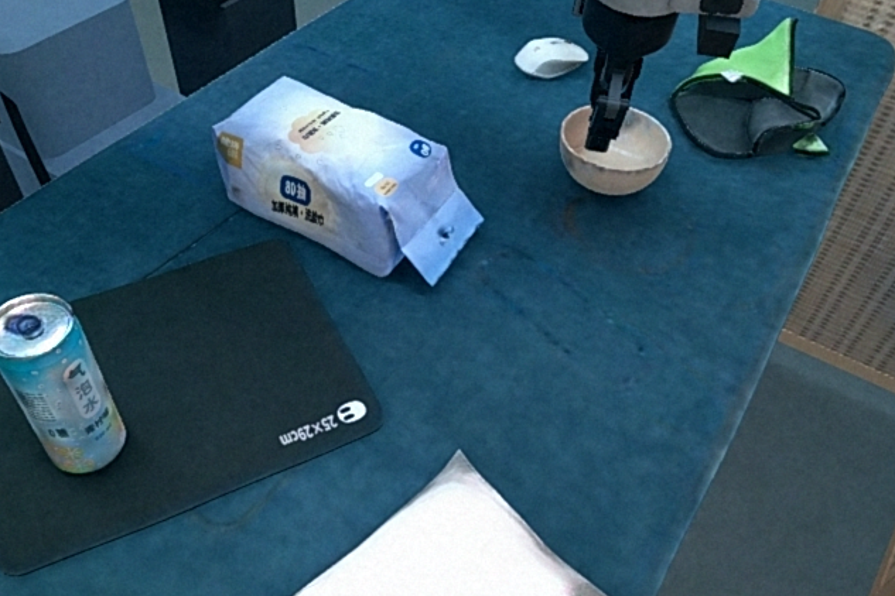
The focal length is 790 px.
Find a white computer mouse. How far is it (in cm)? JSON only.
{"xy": [537, 55], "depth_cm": 100.2}
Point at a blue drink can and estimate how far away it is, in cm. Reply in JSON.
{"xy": [54, 346], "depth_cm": 49.9}
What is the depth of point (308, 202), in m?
0.744
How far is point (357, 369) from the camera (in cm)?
68.3
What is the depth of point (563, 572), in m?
0.545
